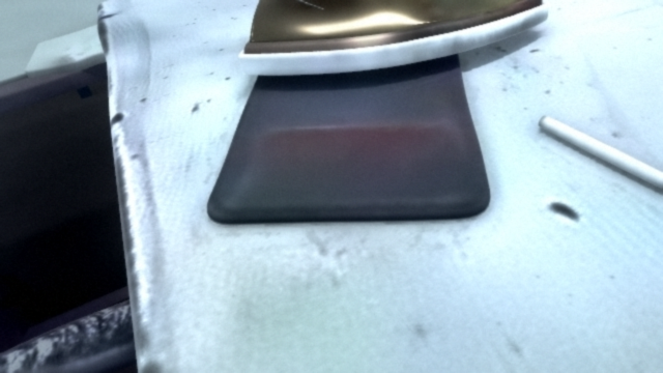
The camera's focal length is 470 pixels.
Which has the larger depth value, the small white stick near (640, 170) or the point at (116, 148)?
The point at (116, 148)
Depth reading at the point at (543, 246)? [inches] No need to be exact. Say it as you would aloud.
Eight inches
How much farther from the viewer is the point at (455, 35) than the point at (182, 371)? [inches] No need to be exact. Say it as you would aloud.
Five inches
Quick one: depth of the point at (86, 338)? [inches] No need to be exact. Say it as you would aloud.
Thirty-four inches
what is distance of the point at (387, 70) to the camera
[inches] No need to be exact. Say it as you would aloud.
Twelve inches
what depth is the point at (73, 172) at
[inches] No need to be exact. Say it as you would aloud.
Sixty-four inches
